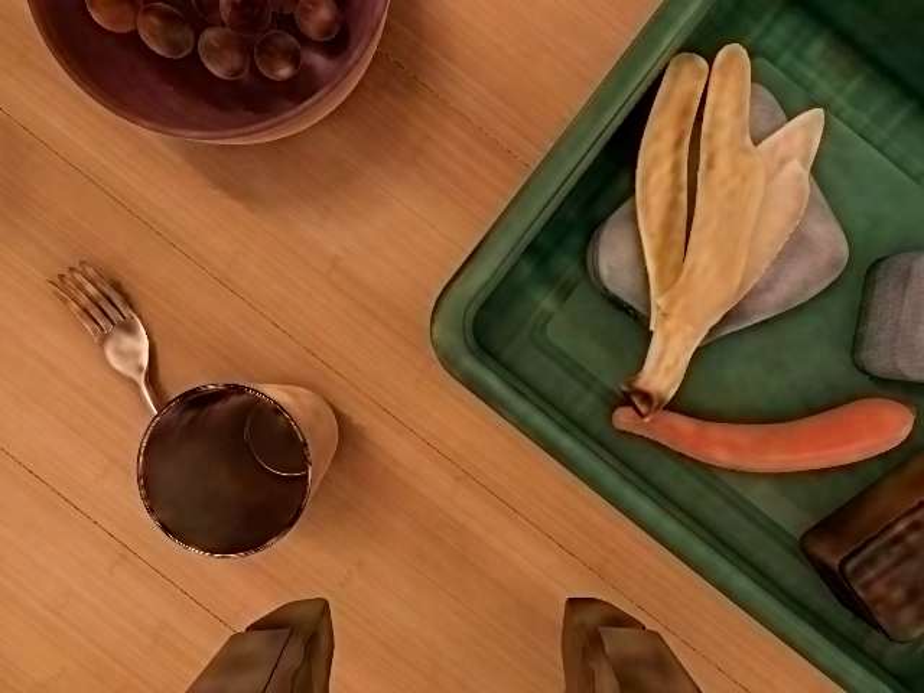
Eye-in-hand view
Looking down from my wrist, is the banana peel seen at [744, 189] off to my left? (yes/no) No
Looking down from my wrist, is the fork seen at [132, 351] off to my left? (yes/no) Yes
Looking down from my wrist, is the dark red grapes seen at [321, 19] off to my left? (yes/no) Yes
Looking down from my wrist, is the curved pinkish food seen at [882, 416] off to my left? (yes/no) No
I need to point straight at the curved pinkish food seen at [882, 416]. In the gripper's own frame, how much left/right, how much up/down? Right 8.0 inches, then down 1.6 inches
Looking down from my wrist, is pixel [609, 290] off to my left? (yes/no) No
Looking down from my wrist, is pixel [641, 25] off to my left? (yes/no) No
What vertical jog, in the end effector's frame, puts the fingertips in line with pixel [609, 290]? Up 0.5 inches
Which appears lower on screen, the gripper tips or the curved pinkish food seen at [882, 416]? The gripper tips
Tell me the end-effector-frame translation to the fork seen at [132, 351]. Left 6.9 inches, then down 0.9 inches, then forward 7.0 inches
